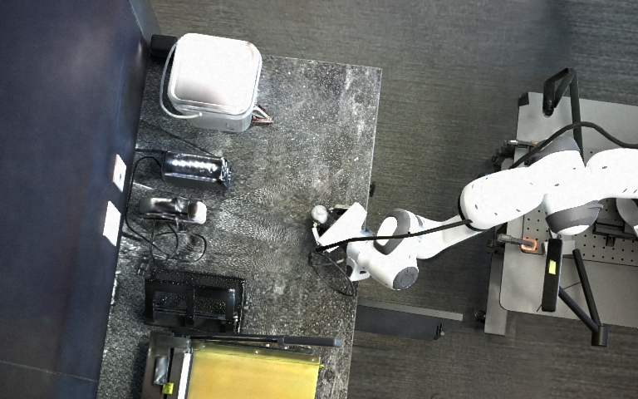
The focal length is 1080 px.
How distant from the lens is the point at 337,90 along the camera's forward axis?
283.1 centimetres

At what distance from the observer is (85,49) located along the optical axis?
2168 mm

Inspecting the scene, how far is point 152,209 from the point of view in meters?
2.69

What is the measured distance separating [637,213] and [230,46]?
43.14 inches

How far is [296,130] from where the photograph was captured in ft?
9.21

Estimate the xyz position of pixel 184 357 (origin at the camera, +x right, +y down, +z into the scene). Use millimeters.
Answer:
(-324, 381, 2607)

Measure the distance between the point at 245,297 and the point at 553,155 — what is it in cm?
86.5

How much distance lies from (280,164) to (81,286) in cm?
65.3

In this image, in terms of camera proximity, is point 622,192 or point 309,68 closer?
point 622,192

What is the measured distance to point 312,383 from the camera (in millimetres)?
2623

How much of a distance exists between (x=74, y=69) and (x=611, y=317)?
1523mm

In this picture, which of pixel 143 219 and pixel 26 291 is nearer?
pixel 26 291

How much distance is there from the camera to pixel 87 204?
2.35 m

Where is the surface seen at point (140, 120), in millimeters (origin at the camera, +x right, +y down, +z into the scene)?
(-464, -204, 2808)

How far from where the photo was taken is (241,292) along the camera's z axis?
2.71 meters

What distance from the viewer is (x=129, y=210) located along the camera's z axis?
108.61 inches

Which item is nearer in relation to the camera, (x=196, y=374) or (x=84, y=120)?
(x=84, y=120)

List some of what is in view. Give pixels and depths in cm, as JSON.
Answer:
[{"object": "open cupboard door", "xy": [409, 322], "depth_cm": 298.2}, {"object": "black electric pencil sharpener", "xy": [205, 171], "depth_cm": 267.8}, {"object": "small black white appliance", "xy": [181, 214], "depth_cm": 269.9}]
